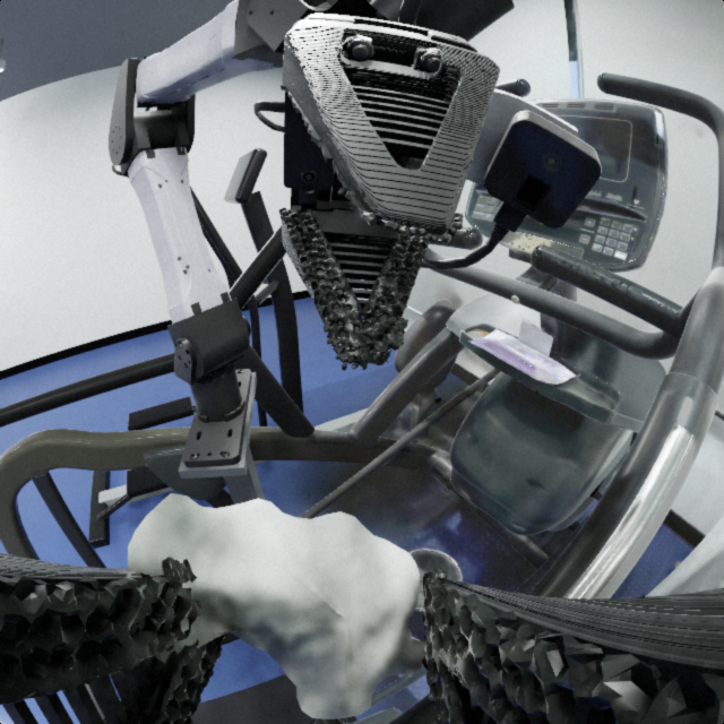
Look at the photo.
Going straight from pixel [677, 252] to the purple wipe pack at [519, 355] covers 105 cm.
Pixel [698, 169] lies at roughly 74 cm from the camera.
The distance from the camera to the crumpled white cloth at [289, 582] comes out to 5 cm.
